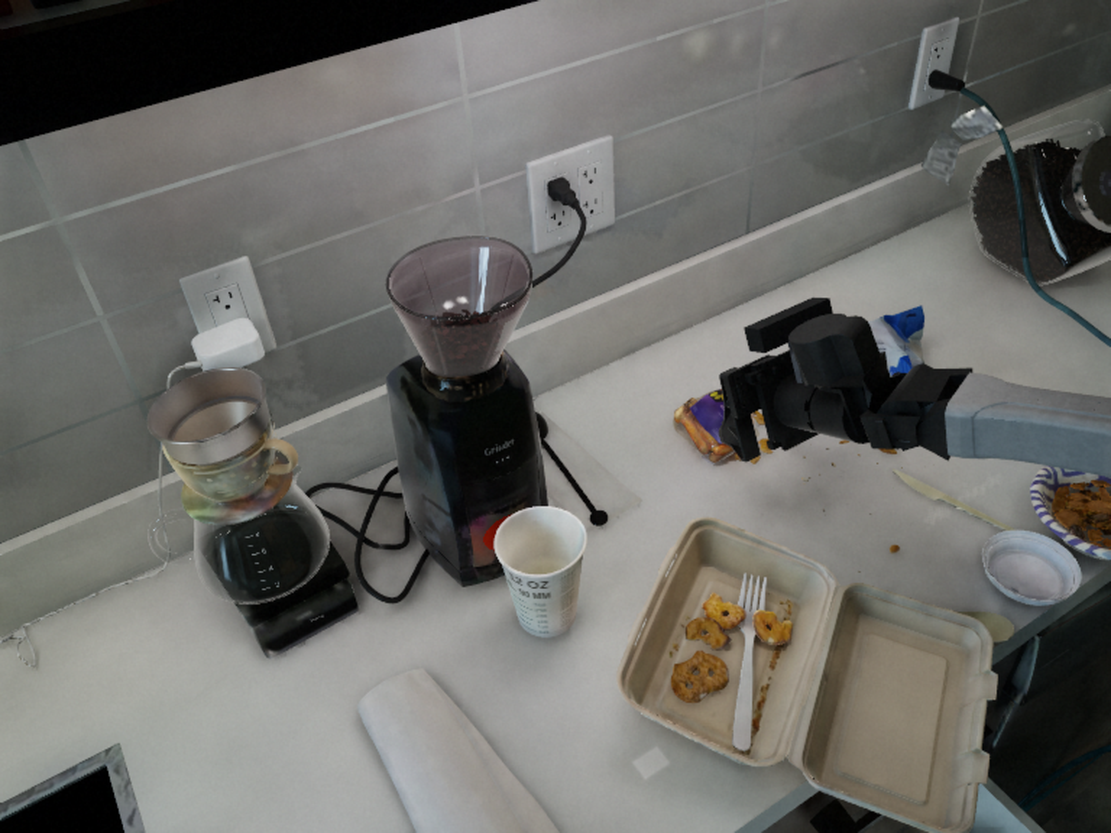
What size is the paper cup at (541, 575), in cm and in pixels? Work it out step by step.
Real size: about 13.5 cm
Edge pixels: (541, 506), (541, 637)
Size in pixels = 637 - 506 = 131 px
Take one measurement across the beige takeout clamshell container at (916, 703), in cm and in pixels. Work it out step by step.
Real size: about 31.7 cm
Edge pixels: (642, 607), (982, 738)
Size in pixels = sqrt((982 - 642)^2 + (738 - 607)^2) = 364 px
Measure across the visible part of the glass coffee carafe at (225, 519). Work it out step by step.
Real size: about 16.0 cm
Edge pixels: (147, 540), (309, 498)
Size in pixels = sqrt((309 - 147)^2 + (540 - 498)^2) = 167 px
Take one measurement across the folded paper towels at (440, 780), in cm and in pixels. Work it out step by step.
Real size: about 9.0 cm
Edge pixels: (406, 809), (487, 743)
Size in pixels = sqrt((487 - 406)^2 + (809 - 743)^2) = 104 px
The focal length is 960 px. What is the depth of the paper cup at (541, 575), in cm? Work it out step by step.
Depth = focal length * real size / size in pixels = 960 * 13.5 / 131 = 98.9 cm
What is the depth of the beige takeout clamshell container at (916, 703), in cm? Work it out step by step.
Depth = focal length * real size / size in pixels = 960 * 31.7 / 364 = 83.6 cm
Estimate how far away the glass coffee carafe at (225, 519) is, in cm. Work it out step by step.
Depth = focal length * real size / size in pixels = 960 * 16.0 / 167 = 92.0 cm
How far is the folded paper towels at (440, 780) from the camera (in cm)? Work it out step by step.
Depth = focal length * real size / size in pixels = 960 * 9.0 / 104 = 83.1 cm
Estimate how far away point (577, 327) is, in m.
1.232
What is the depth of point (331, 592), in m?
1.010
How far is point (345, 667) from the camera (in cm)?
95.9
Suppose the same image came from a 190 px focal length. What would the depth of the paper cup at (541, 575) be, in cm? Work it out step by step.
Depth = focal length * real size / size in pixels = 190 * 13.5 / 131 = 19.6 cm
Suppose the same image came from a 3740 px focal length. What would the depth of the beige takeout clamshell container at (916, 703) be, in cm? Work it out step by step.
Depth = focal length * real size / size in pixels = 3740 * 31.7 / 364 = 325.7 cm
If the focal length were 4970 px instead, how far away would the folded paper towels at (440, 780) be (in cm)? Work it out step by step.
Depth = focal length * real size / size in pixels = 4970 * 9.0 / 104 = 430.1 cm
